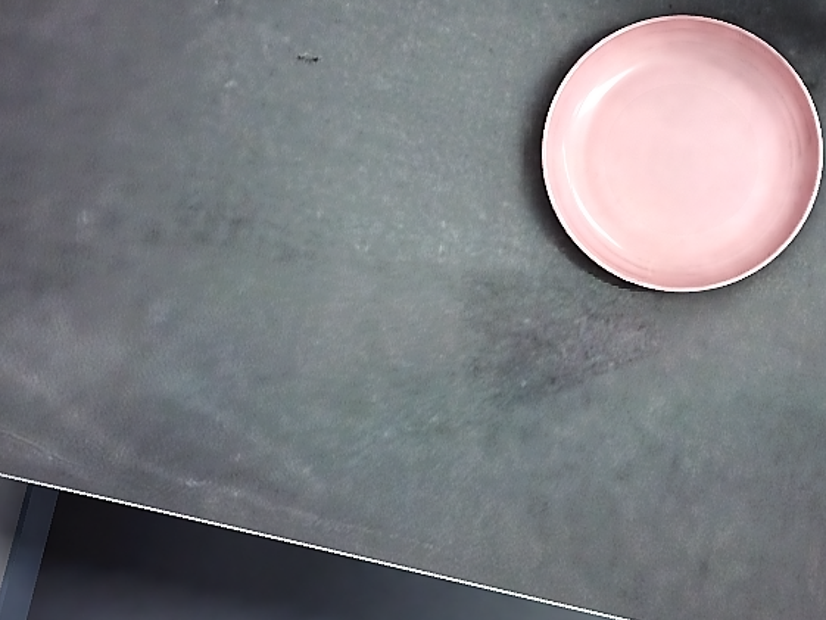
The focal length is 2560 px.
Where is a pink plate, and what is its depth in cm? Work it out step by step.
Location: (695, 140)
Edge pixels: (583, 54), (780, 251)
Size in pixels = √((780 - 583)² + (251 - 54)²) = 279 px
True size ≈ 19.7 cm
Depth = focal length · true size / size in pixels = 2560 · 19.7 / 279 = 180.8 cm
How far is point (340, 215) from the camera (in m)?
1.826
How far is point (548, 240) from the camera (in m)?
1.818
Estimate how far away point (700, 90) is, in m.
1.827
